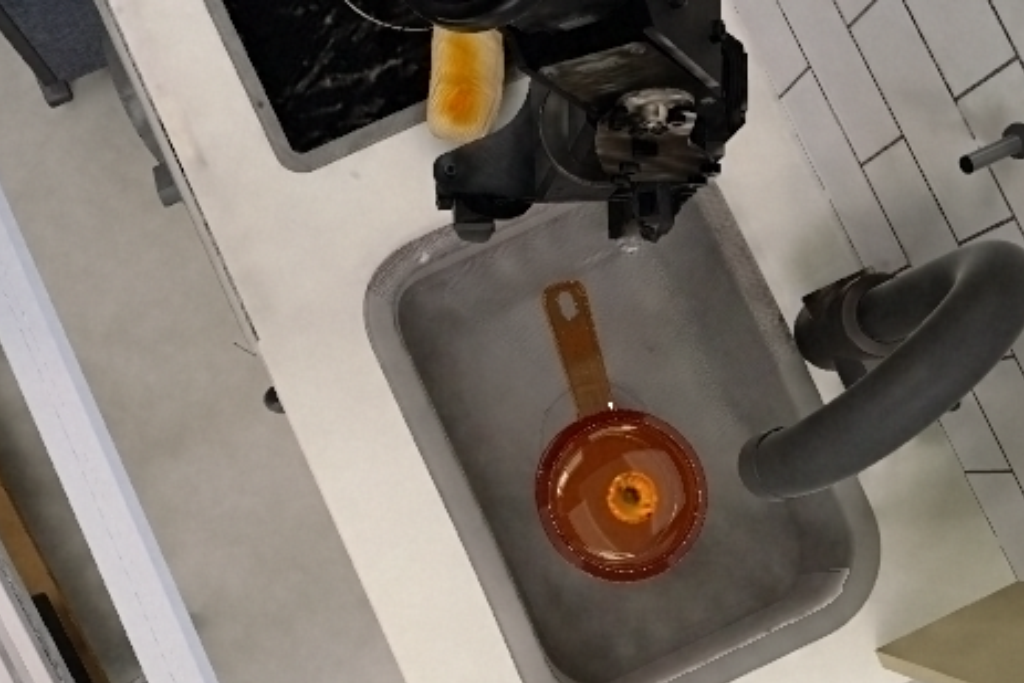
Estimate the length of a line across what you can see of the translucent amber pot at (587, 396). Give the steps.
Physical span ≈ 6.8 cm
Endpoints: (560, 282), (594, 412)
Apparent span = √((594 − 560)² + (412 − 282)²) = 134 px
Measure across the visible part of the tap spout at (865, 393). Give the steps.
Physical span ≈ 11.4 cm
Endpoints: (760, 499), (1017, 243)
Apparent span = √((1017 − 760)² + (499 − 243)²) = 363 px
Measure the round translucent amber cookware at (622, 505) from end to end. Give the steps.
Physical span ≈ 8.5 cm
Endpoints: (622, 409), (622, 581)
Apparent span = 581 − 409 = 172 px
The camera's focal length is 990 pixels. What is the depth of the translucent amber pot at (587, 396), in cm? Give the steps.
Distance = focal length × physical span / apparent span = 990 × 6.8 / 134 = 50.2 cm
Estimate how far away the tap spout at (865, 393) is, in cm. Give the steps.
Distance = focal length × physical span / apparent span = 990 × 11.4 / 363 = 31.1 cm
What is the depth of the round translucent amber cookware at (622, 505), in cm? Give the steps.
Distance = focal length × physical span / apparent span = 990 × 8.5 / 172 = 48.9 cm
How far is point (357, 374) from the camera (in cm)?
45.9
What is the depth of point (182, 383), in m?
1.14
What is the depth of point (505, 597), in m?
0.45
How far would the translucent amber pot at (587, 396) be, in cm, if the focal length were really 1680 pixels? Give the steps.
Distance = focal length × physical span / apparent span = 1680 × 6.8 / 134 = 85.3 cm
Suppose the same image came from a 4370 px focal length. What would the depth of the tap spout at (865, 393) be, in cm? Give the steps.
Distance = focal length × physical span / apparent span = 4370 × 11.4 / 363 = 137.2 cm
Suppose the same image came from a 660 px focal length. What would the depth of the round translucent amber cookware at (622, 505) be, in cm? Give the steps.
Distance = focal length × physical span / apparent span = 660 × 8.5 / 172 = 32.6 cm
